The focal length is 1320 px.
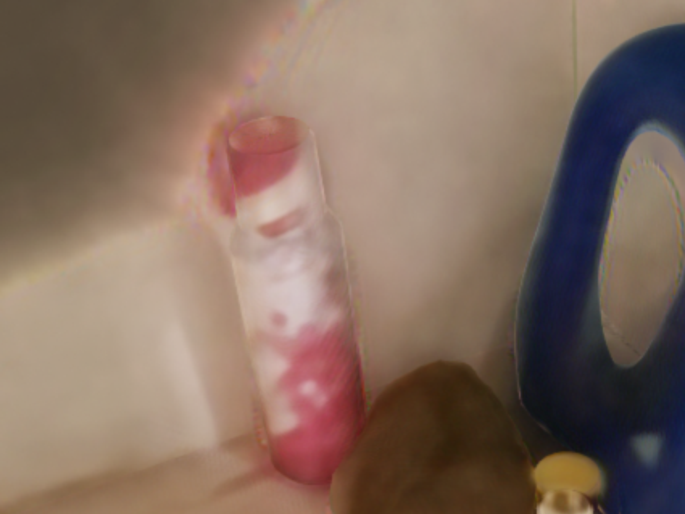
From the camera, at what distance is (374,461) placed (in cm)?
48.1

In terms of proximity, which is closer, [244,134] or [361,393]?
[244,134]

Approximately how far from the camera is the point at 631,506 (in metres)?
0.50

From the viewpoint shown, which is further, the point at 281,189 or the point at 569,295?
the point at 569,295

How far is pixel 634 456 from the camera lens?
49.4 cm

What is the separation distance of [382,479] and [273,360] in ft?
0.23

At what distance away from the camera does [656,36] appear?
0.47 metres

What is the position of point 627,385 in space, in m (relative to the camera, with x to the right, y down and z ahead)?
(0.110, 0.050, 0.503)

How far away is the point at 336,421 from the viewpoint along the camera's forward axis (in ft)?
1.75

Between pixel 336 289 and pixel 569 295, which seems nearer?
pixel 336 289

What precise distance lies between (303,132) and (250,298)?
0.223ft

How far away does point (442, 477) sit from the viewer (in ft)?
1.53

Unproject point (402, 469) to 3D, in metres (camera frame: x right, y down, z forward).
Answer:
(0.021, 0.076, 0.472)

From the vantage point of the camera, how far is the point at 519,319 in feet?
1.88

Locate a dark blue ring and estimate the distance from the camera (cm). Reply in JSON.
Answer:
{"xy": [663, 466], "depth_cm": 47.6}

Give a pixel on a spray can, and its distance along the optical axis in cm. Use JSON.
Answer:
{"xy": [305, 377], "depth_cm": 51.8}

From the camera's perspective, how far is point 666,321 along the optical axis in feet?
1.55

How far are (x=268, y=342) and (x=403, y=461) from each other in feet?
0.25

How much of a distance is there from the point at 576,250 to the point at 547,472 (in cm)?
9.1
